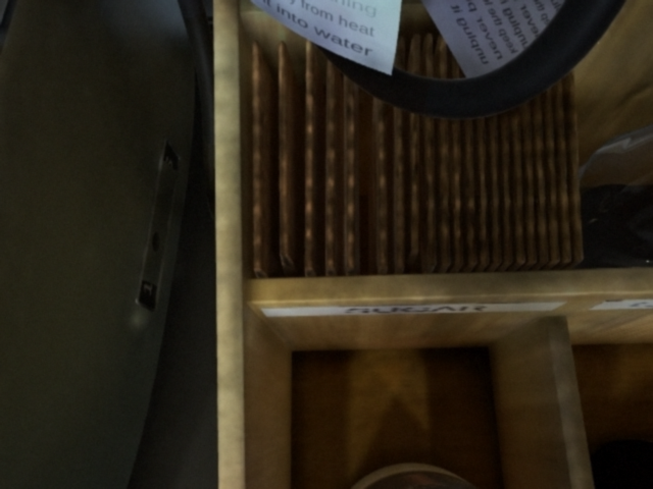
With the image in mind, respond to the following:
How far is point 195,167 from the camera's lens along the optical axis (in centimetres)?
28.3

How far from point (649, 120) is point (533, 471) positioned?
138 mm

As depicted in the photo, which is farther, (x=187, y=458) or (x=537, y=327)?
(x=187, y=458)

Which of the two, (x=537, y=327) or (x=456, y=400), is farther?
(x=456, y=400)

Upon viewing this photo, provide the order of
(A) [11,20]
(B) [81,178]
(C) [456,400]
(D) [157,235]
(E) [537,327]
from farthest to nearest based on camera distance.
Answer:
(C) [456,400] > (D) [157,235] > (E) [537,327] > (B) [81,178] > (A) [11,20]

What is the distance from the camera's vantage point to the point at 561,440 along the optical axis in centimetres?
15.5

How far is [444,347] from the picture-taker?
23.6 cm

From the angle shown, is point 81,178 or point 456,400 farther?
point 456,400

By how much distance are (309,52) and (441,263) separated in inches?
2.62

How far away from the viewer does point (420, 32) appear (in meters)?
0.15

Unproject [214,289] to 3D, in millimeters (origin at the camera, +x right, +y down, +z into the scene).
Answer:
(-56, 23, 261)

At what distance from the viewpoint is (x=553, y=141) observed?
5.37 inches

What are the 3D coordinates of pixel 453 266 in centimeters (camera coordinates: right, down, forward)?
(3.3, 0.6, 13.7)

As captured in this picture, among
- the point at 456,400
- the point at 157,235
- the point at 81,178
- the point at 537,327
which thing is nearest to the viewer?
the point at 81,178

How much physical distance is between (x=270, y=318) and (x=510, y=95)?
9.7 cm

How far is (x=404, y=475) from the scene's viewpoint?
18.0 centimetres

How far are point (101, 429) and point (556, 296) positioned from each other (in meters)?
0.15

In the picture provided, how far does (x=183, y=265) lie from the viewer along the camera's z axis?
26.6cm

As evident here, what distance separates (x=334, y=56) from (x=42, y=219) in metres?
0.08

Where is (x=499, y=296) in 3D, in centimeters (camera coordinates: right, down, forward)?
(4.6, 1.4, 13.8)

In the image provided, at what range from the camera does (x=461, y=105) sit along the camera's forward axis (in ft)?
0.34

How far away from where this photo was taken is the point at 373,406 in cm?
23.0

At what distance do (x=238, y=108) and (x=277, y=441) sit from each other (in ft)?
0.38
